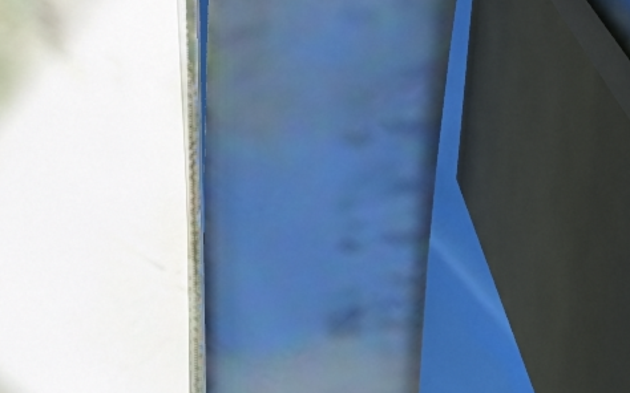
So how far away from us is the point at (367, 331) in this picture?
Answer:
107 mm
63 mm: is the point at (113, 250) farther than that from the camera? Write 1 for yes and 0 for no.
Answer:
1
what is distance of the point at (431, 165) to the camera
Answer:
99 mm
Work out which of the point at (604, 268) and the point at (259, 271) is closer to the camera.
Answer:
the point at (604, 268)
